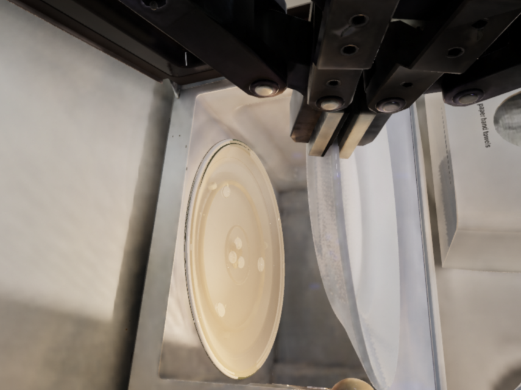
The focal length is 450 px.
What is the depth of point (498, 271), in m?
0.545
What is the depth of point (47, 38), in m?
0.351
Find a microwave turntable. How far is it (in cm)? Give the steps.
Location: (225, 219)
Opposite edges: (234, 139), (234, 379)
Size in pixels = 379 − 139 = 240 px
True size ≈ 25.7 cm
Distance = focal length × true size ÷ size in pixels = 450 × 25.7 ÷ 240 = 48.2 cm
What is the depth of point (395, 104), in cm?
11.9
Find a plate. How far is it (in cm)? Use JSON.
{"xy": [366, 182], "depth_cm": 29.8}
